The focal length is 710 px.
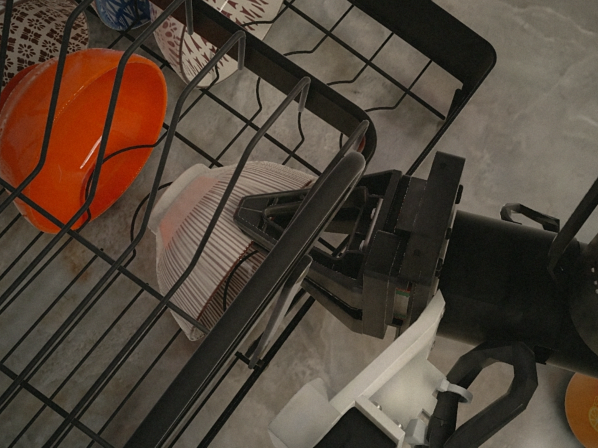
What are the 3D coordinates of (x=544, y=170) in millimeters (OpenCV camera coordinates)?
(182, -40, 515)

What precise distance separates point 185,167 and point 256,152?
49 mm

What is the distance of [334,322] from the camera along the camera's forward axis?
463 millimetres

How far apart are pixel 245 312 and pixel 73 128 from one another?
312 millimetres

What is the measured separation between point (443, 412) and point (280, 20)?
1.109 feet

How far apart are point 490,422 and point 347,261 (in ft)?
0.306

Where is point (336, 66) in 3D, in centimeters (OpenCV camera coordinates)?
(2.8, -11.6, 52.2)

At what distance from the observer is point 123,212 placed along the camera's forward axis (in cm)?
47.0

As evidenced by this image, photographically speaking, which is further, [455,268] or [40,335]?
[40,335]

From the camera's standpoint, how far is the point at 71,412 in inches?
9.44

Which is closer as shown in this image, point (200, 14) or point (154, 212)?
point (200, 14)

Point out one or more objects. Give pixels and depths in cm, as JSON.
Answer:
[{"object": "black dish rack", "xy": [466, 60], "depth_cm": 47.9}]

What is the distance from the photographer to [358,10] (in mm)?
539

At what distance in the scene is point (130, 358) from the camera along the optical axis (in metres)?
0.442

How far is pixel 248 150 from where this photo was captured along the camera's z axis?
0.213 meters

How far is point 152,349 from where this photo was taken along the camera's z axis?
0.445 m

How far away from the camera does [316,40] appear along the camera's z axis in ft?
1.727

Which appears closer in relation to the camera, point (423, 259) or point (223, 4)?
point (423, 259)
